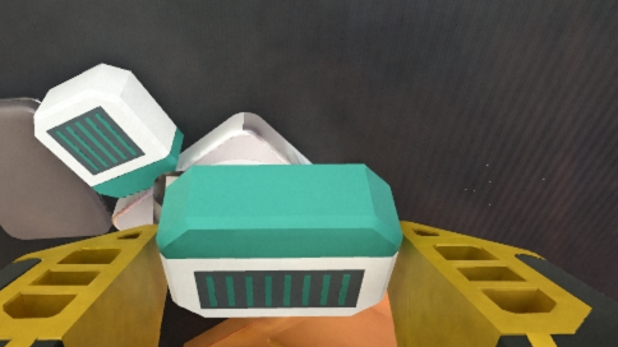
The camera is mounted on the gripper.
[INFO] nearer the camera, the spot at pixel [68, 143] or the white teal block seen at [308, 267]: white teal block seen at [308, 267]
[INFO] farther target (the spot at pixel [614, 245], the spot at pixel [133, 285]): spot at pixel [614, 245]
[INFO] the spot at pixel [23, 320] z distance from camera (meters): 0.073
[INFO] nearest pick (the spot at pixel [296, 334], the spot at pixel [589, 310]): spot at pixel [589, 310]
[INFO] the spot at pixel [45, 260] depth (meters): 0.098
